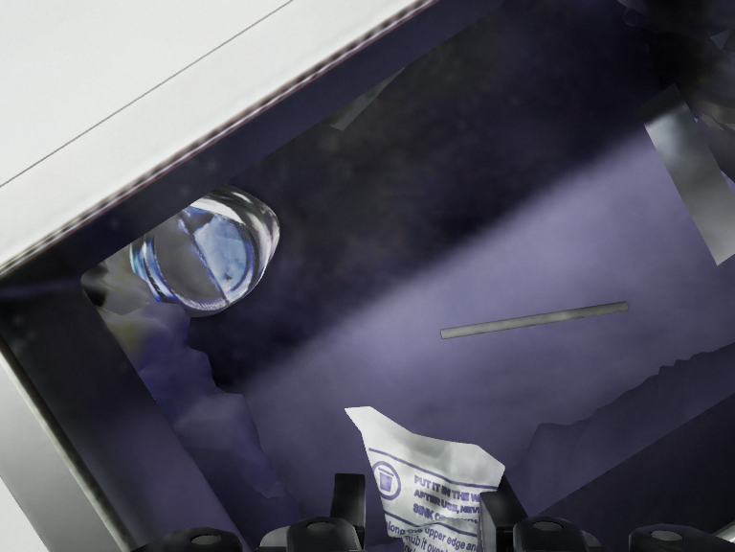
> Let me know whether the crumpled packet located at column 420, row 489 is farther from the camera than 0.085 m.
yes
